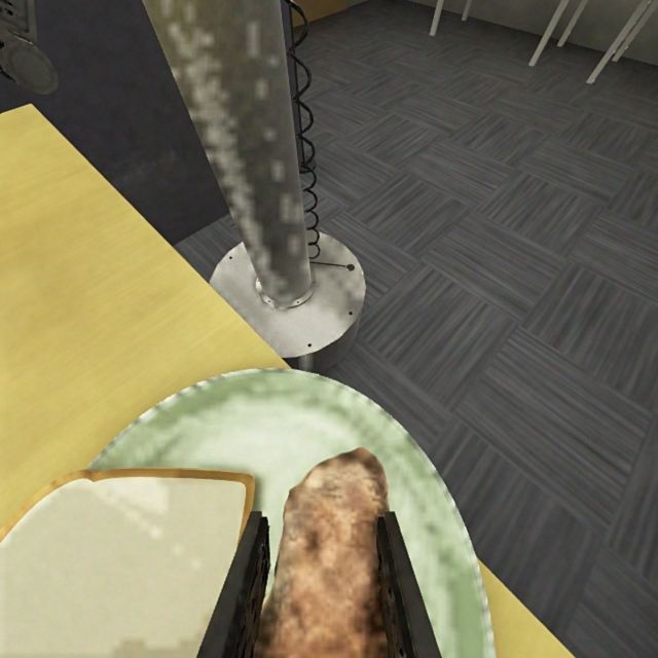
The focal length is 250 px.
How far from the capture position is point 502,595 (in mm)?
134

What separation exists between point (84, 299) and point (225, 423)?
17.8 centimetres

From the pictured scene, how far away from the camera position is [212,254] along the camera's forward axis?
122.1 centimetres

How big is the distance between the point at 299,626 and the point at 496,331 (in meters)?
1.181

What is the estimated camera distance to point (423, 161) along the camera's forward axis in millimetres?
1548

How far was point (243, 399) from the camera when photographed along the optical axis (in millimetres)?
169

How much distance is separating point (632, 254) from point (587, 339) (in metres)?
0.618

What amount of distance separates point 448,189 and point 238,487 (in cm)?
173.0

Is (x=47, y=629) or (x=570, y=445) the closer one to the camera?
(x=47, y=629)

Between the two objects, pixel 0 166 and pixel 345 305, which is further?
pixel 345 305

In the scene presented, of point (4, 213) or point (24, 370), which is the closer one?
point (24, 370)

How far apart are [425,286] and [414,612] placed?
1176 mm

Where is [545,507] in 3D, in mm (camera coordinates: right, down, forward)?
(661, 545, 762)

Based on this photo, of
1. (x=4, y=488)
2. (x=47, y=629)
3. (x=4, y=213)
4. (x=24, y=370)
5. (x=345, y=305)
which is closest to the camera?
(x=47, y=629)

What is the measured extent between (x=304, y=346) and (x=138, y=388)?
0.534 metres

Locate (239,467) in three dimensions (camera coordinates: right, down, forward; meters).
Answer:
(-0.056, 0.087, 0.156)

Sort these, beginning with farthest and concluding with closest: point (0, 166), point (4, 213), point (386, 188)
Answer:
1. point (386, 188)
2. point (0, 166)
3. point (4, 213)

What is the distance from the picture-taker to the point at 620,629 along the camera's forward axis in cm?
64.6

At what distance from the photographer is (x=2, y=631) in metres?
0.101

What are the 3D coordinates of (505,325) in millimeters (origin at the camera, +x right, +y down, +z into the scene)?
(734, -15, 1040)

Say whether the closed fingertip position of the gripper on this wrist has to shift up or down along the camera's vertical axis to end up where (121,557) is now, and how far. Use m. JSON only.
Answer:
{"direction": "down", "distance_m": 0.032}

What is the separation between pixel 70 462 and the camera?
0.163 m

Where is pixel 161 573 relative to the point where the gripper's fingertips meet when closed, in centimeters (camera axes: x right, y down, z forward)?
(-7.6, 3.9, 2.8)

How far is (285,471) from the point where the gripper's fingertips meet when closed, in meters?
0.071

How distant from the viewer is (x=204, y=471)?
13.7cm

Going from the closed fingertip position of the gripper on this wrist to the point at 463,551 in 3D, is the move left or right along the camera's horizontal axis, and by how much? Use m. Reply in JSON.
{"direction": "right", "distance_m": 0.066}

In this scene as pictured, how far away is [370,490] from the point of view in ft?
0.312
